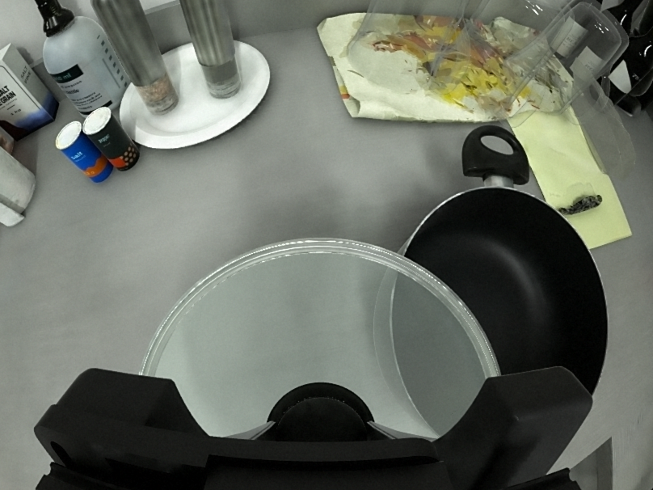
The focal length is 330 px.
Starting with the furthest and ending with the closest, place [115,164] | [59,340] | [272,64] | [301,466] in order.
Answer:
1. [272,64]
2. [115,164]
3. [59,340]
4. [301,466]

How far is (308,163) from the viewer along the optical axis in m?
0.385

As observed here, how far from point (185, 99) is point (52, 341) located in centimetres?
37.8

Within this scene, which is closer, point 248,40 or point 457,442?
point 457,442

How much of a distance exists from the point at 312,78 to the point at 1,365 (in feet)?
2.029

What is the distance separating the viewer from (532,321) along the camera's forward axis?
33.4 cm

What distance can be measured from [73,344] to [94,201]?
18.6 centimetres

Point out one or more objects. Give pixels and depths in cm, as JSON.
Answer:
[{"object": "patterned cloth", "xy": [333, 31], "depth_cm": 46.6}]

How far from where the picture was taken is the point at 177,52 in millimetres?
425

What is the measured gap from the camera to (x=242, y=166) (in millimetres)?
379

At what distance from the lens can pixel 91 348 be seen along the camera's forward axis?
296 millimetres

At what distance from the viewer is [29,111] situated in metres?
0.349

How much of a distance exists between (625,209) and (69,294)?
34.74 inches

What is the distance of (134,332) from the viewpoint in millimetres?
308

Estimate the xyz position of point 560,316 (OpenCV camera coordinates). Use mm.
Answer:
(279, 80, 311)

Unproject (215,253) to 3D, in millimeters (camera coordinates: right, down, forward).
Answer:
(-122, 8, 343)

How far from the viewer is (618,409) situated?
0.303 meters

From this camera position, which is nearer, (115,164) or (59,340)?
(59,340)
